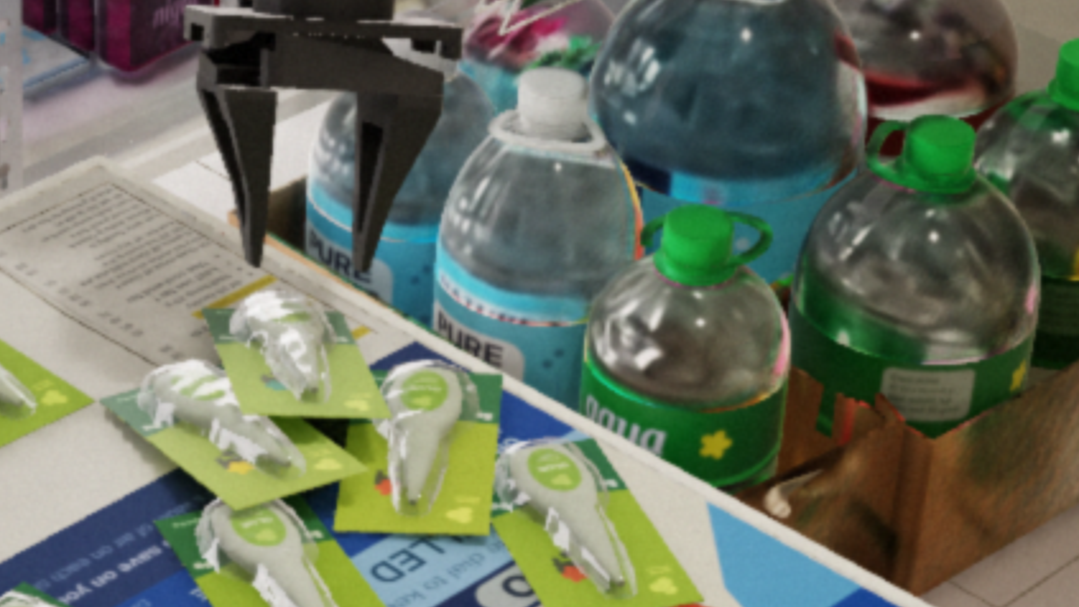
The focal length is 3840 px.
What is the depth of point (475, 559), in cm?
148.2
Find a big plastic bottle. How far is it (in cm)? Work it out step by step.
Location: (922, 317)
Edges: (793, 276), (1040, 276)
Size in pixels = 1040 - 793 = 247 px
Physical size: about 18.0 cm
Depth = focal length * physical size / size in pixels = 3840 * 18.0 / 247 = 279.8 cm
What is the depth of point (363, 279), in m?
2.93
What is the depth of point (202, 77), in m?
1.54
